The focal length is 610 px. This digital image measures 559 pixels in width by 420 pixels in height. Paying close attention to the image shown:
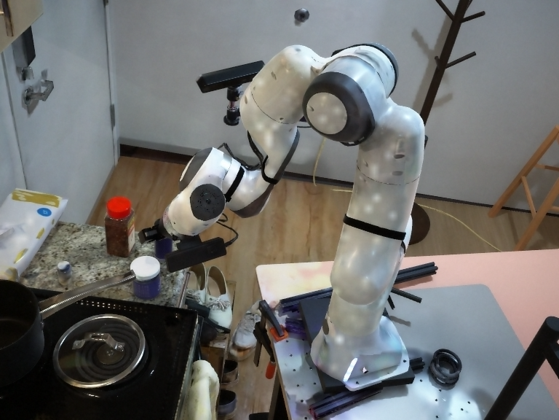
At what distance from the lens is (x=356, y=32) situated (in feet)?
8.866

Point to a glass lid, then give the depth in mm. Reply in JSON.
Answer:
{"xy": [79, 352], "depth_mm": 1186}

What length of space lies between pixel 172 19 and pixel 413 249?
1.544 metres

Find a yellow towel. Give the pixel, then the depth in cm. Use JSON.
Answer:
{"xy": [201, 410], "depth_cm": 122.0}

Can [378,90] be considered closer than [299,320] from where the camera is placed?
Yes

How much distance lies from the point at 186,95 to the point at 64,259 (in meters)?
1.637

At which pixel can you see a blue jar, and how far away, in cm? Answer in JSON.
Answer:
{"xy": [151, 292], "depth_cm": 139.4}

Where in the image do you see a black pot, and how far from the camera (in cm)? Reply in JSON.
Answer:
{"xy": [20, 313], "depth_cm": 122.9}

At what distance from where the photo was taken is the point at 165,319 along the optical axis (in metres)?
1.305

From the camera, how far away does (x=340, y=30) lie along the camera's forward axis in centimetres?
270.3

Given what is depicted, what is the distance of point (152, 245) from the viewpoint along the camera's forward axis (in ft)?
5.074

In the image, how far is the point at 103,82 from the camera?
2.710m

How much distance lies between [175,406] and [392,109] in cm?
67.2

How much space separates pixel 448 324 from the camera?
60.63 inches

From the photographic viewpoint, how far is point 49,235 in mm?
1530

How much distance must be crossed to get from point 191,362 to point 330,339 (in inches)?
11.64

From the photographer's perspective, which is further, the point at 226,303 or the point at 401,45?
the point at 401,45

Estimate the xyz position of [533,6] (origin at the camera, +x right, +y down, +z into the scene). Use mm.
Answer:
(1072, -857, 2577)

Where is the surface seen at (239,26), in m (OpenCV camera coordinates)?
(-0.180, -0.818, 2.723)

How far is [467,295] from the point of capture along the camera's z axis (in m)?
1.622

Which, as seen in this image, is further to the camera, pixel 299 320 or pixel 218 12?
pixel 218 12
